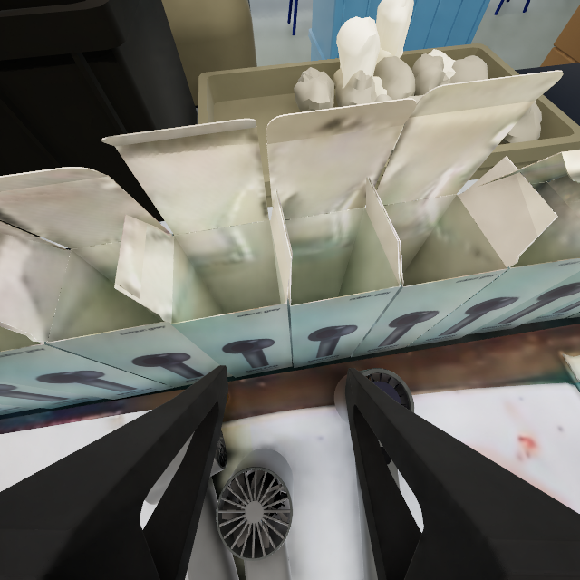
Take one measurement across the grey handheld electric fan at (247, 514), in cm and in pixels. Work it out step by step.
Real size: about 5.5 cm
Opposite edges: (215, 514), (292, 514)
Apparent size = 292 - 215 = 77 px
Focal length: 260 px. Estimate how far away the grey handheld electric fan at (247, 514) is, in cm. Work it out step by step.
Depth = focal length * real size / apparent size = 260 * 5.5 / 77 = 18.6 cm
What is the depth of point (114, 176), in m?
0.331
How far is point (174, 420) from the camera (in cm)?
6.6
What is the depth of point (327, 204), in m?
0.177
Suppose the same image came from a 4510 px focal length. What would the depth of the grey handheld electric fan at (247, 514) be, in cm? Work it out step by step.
Depth = focal length * real size / apparent size = 4510 * 5.5 / 77 = 322.1 cm
